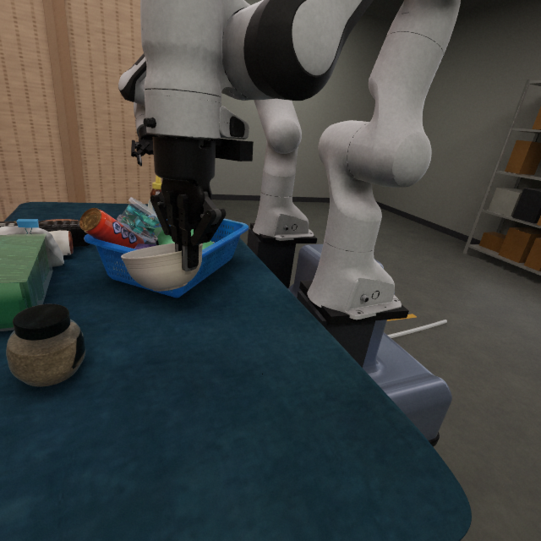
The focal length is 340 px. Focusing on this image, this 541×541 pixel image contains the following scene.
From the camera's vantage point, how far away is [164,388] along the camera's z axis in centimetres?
50.4

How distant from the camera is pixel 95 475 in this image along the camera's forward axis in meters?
0.376

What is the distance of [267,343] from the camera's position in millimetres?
635

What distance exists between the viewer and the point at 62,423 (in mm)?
430

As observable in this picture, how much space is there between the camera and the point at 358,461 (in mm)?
430

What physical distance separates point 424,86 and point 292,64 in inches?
15.42

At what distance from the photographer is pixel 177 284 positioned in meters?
0.489

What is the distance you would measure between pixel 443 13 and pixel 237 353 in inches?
26.54

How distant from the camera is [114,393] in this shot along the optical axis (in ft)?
1.588

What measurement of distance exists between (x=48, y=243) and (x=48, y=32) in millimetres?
1136

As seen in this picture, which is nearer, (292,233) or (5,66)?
(292,233)

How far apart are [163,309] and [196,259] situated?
0.277m

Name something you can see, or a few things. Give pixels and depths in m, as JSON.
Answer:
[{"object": "ridged bowl", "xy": [157, 270], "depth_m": 0.460}, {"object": "white plastic package", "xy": [57, 256], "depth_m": 0.805}, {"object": "clear container", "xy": [129, 214], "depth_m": 0.759}, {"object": "spice jar", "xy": [66, 348], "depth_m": 0.470}]

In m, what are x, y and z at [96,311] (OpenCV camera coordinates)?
(-0.342, 0.081, 0.666)

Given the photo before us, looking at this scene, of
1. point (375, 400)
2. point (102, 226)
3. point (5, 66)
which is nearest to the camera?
point (375, 400)

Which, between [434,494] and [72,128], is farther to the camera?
[72,128]

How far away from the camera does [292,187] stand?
114.9 cm

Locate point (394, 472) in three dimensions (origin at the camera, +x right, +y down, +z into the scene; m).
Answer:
(0.154, 0.251, 0.421)
